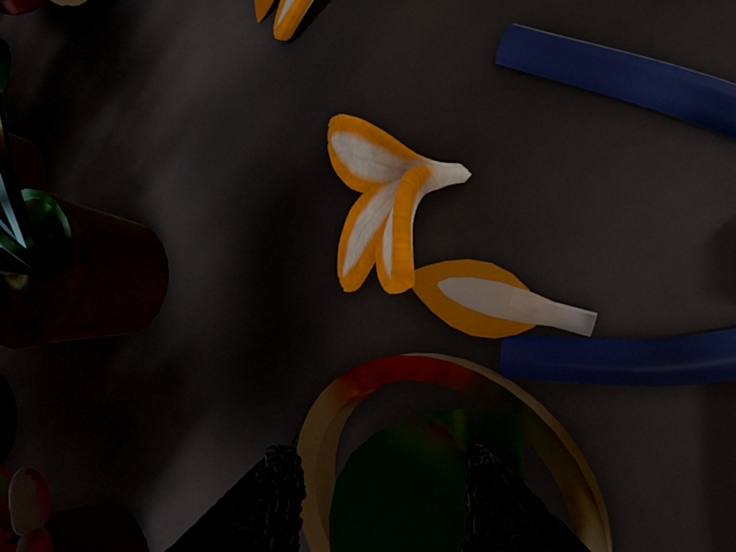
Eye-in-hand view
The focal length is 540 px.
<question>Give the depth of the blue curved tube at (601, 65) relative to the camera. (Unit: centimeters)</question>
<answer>Its depth is about 14.2 centimeters.</answer>
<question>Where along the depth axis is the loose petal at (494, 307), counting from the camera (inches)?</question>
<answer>About 5.9 inches from the camera.</answer>
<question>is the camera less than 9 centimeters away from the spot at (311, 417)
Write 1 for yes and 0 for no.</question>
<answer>0</answer>
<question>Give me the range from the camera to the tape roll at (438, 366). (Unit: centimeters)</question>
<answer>About 14.9 centimeters from the camera.</answer>
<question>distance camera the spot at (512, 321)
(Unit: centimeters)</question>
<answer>It's about 14.9 centimeters away.</answer>
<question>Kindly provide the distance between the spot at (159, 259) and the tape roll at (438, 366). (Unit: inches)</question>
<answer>It comes to 4.7 inches.</answer>
